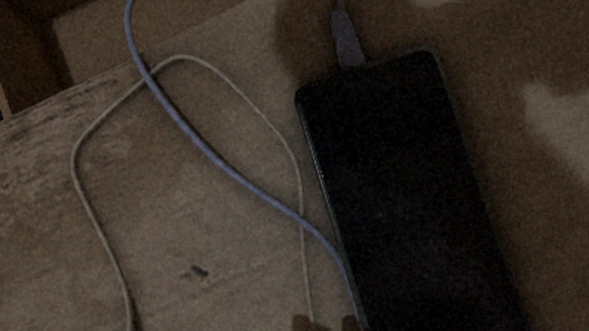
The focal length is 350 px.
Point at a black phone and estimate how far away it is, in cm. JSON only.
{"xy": [438, 285], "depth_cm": 17.2}
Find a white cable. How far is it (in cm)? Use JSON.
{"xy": [95, 223], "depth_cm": 20.0}
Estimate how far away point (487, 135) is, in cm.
18.4
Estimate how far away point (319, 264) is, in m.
0.190
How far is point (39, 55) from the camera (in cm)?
36.2
